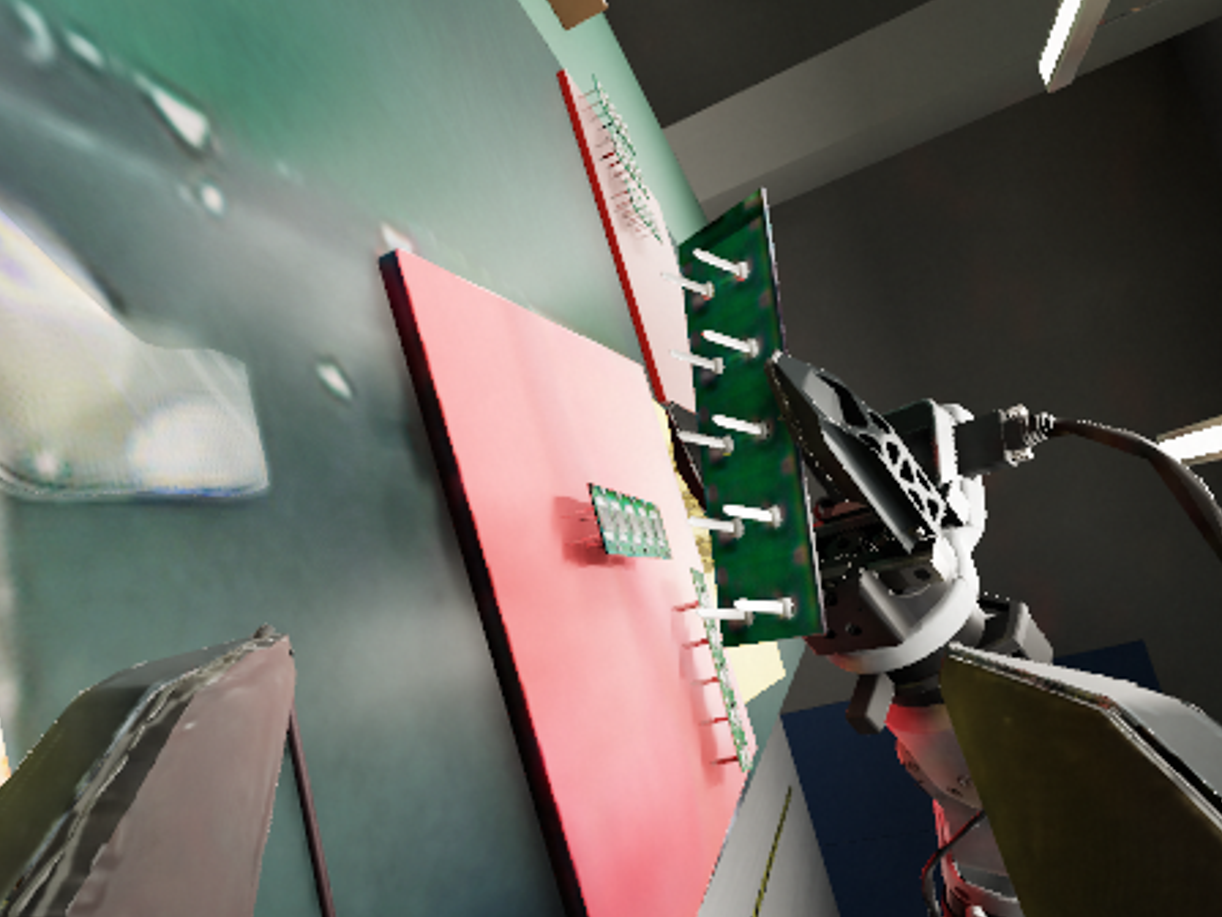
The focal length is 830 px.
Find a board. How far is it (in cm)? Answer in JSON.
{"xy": [740, 440], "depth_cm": 28.4}
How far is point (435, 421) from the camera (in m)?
0.37
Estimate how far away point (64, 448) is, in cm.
19.5
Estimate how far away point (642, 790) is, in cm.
46.8
